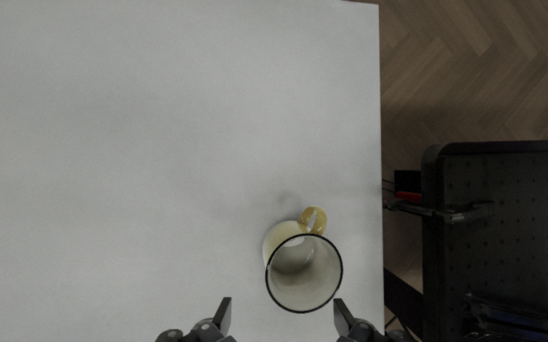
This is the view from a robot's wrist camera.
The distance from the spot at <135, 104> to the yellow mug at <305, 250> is 33 cm.
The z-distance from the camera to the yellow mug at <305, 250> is 32 cm.
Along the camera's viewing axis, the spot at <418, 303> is 42 cm out.
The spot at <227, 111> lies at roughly 31 cm from the camera.
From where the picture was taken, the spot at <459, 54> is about 124 cm away.
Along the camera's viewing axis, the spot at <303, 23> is 33 cm out.
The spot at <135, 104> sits 29 cm from the camera.
